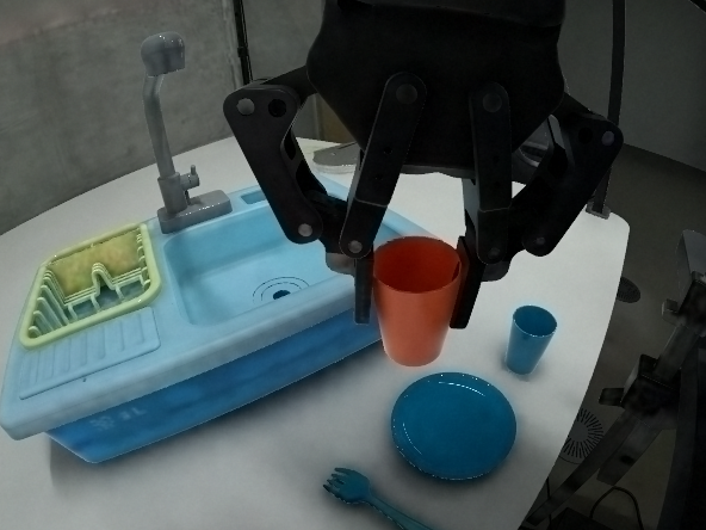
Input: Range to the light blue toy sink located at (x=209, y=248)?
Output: 0.384 m.
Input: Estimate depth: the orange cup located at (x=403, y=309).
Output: 0.146 m.
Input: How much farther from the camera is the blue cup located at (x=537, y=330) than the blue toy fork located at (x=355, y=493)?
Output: 0.089 m.
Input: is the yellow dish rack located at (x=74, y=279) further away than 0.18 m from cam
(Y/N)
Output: Y.
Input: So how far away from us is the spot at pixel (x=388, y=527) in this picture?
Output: 0.200 m.
